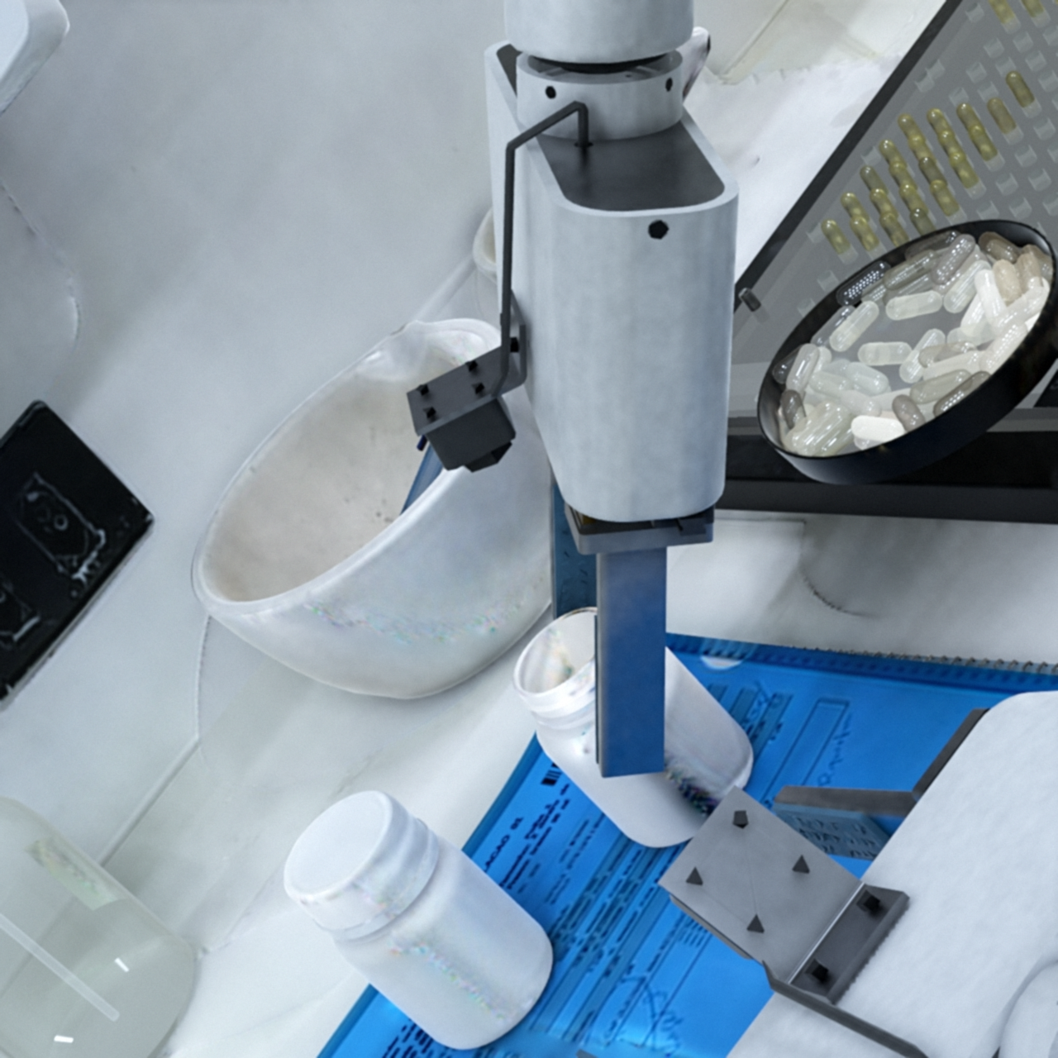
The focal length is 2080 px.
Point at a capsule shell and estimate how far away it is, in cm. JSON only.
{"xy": [910, 267], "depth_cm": 73.7}
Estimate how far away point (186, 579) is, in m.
0.97
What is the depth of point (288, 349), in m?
1.00
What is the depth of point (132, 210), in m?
0.95
